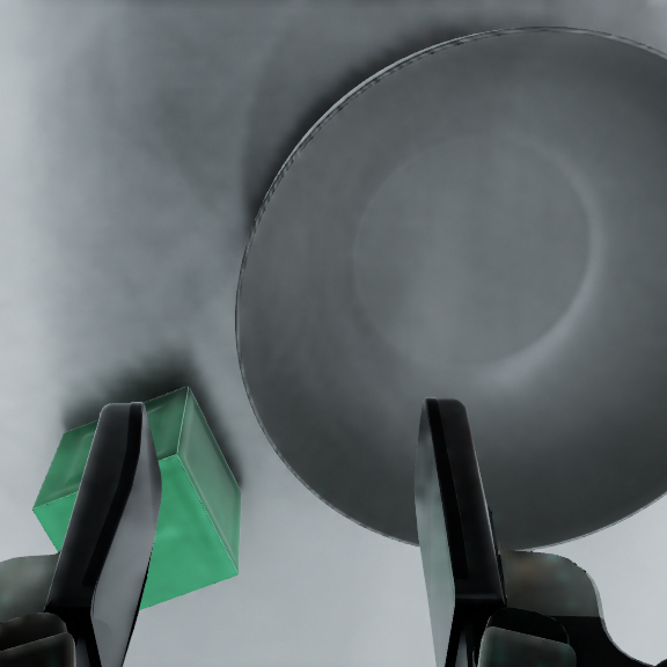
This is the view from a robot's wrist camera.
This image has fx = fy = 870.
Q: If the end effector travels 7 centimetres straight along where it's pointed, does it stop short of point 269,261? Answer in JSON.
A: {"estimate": true}
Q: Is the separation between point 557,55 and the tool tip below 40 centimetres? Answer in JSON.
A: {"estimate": true}
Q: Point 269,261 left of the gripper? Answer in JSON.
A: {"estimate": true}
